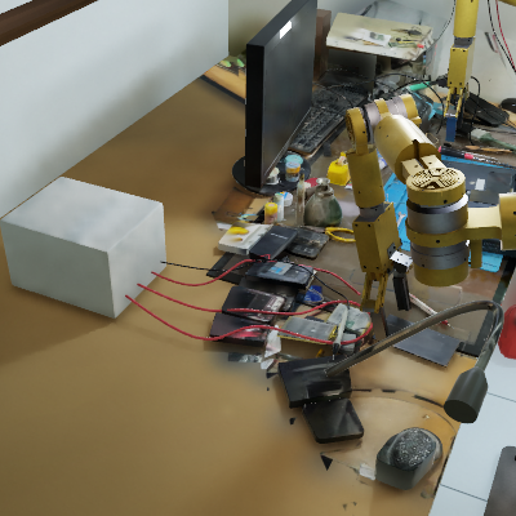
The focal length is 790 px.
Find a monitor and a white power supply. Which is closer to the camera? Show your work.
Monitor: at (276, 116), depth: about 171.1 cm
White power supply: at (67, 234), depth: about 141.0 cm
Depths: 141.0 < 171.1
Closer to the camera: white power supply
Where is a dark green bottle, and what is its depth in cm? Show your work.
Pixel: (328, 209)
Edge pixels: (304, 209), (341, 212)
Apparent size = sqrt((341 - 304)^2 + (212 - 209)^2) = 37 px
Physical size: about 7.9 cm
Depth = focal length * physical size / apparent size = 790 * 7.9 / 37 = 168.7 cm
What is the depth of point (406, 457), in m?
1.124
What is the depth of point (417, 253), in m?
1.055
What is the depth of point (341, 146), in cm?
203.4
